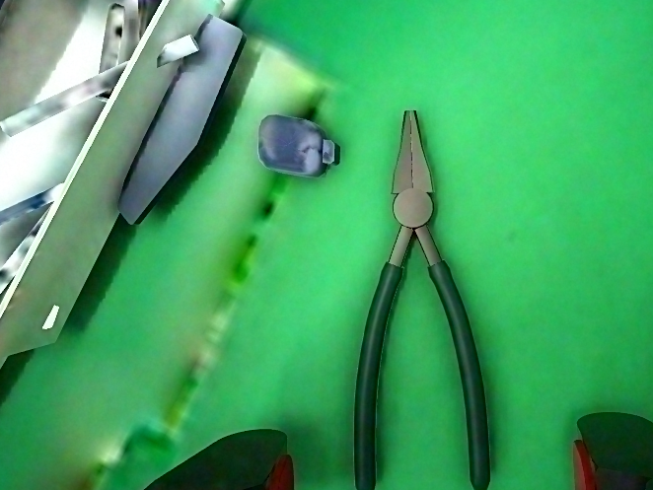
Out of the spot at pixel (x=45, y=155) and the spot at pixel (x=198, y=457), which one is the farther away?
The spot at pixel (x=45, y=155)
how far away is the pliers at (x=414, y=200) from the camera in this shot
22.4cm
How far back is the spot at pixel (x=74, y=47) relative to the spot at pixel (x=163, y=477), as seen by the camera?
5.5cm
